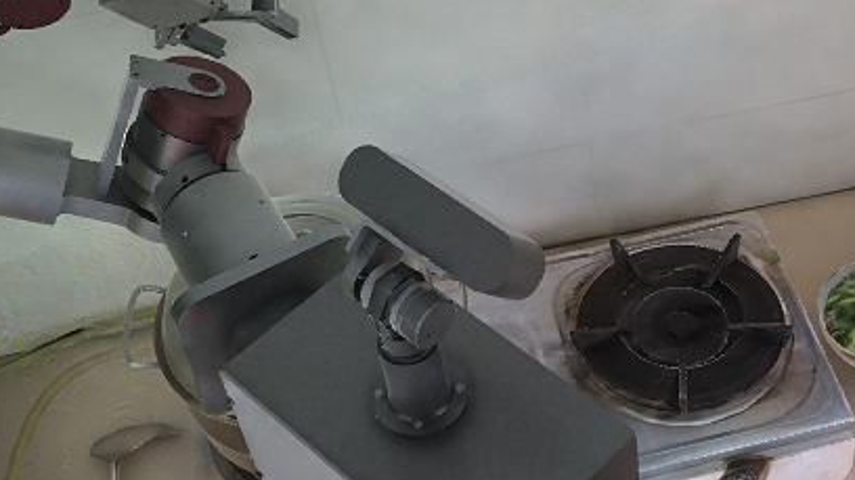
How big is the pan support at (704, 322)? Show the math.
Real size ≈ 24.2 cm
Opposite edges: (574, 327), (785, 320)
Size in the image = √((785 − 574)² + (327 − 320)²) = 211 px
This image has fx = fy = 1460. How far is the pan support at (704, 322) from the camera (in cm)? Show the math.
Distance = focal length × real size / size in the image = 1460 × 24.2 / 211 = 167.5 cm
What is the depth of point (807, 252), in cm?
188.9
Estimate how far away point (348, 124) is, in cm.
172.7
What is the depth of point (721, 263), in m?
1.720
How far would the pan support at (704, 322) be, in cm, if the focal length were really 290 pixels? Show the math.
Distance = focal length × real size / size in the image = 290 × 24.2 / 211 = 33.3 cm
